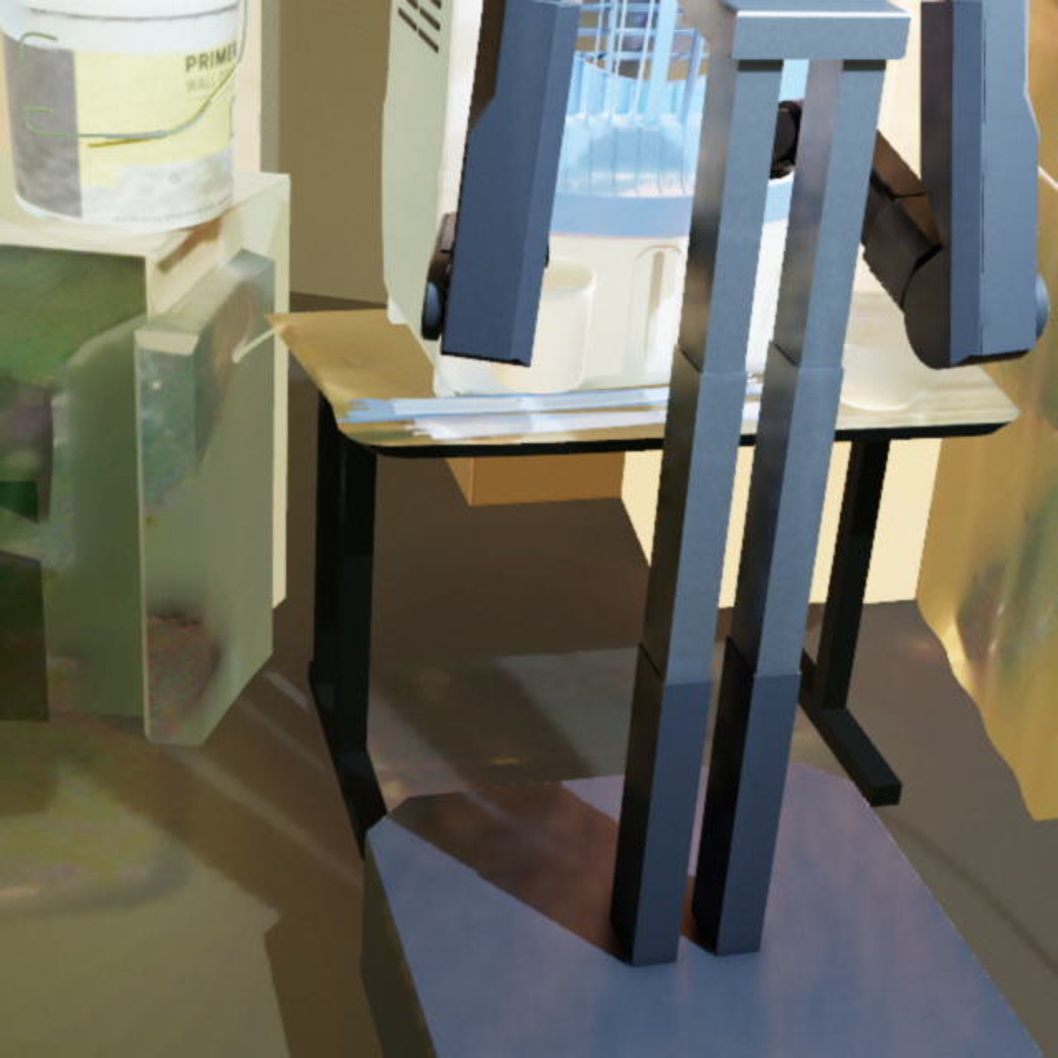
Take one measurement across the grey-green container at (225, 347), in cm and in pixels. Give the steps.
Real size ≈ 65.8 cm
Edges: (204, 284), (204, 742)
Size in pixels = 742 - 284 = 458 px
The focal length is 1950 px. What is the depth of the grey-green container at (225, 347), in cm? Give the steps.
Depth = focal length × real size / size in pixels = 1950 × 65.8 / 458 = 280.2 cm
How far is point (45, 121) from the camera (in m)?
2.468
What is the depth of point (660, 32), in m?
2.270
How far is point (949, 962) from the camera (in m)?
2.092
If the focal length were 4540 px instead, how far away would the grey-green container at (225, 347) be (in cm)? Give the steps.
Depth = focal length × real size / size in pixels = 4540 × 65.8 / 458 = 652.3 cm
